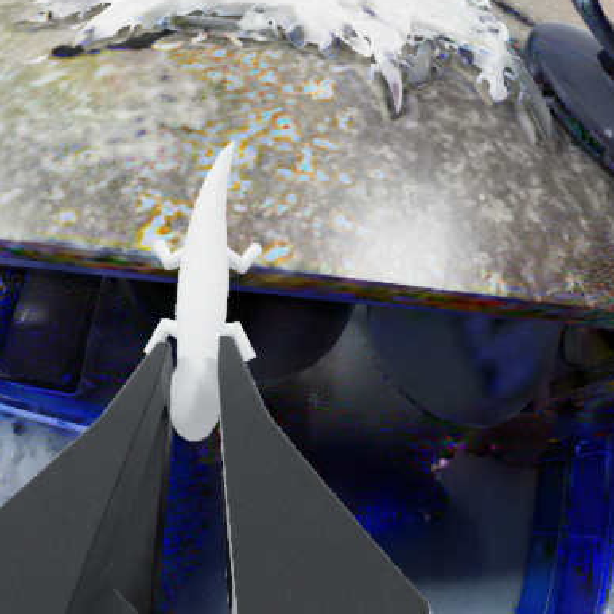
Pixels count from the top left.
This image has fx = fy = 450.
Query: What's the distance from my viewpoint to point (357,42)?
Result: about 246 mm
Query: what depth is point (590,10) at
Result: about 211 mm
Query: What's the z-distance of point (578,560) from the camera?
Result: about 696 mm
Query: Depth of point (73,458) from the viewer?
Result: about 57 mm
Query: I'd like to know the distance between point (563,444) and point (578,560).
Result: about 263 mm
